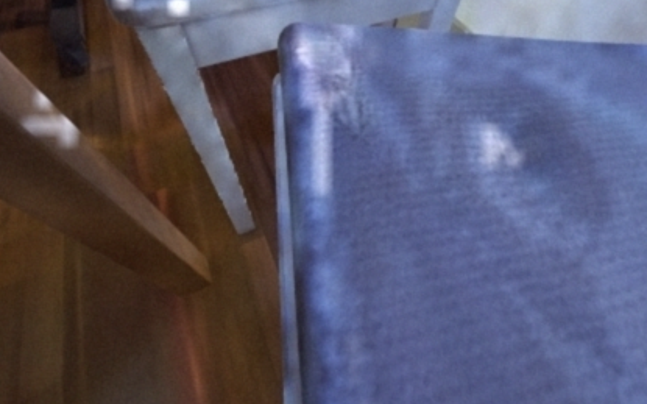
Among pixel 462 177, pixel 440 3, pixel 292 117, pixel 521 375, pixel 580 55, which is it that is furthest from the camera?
pixel 440 3

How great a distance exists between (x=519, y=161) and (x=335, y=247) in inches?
3.73

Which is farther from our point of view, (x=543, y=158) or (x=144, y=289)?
(x=144, y=289)

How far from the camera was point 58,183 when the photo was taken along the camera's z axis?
0.885 ft

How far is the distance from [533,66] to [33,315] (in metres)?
0.780

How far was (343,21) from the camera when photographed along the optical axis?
344 mm

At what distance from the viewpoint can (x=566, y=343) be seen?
89mm

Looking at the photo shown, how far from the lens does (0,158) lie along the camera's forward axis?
23.3 centimetres

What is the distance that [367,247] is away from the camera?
4.06 inches

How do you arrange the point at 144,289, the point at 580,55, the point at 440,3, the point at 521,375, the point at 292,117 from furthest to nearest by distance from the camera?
the point at 144,289 → the point at 440,3 → the point at 580,55 → the point at 292,117 → the point at 521,375

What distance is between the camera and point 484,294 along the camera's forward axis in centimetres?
9.5

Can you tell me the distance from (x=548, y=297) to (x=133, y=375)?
61.8 cm

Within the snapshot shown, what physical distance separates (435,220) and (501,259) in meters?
0.025

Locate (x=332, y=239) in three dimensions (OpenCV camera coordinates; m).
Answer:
(0.005, 0.011, 0.105)

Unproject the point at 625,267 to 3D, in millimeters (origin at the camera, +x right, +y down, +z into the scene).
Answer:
(108, 22, 99)

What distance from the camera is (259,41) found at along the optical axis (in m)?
0.319

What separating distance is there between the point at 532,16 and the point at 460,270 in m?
0.717

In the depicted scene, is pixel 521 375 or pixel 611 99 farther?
pixel 611 99

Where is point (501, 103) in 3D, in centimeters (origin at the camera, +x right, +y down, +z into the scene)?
(9.1, -5.0, 13.7)

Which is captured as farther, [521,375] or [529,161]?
[529,161]

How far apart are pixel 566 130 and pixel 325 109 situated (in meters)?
0.116

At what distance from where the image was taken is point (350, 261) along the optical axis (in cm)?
10.2

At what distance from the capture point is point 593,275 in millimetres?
98
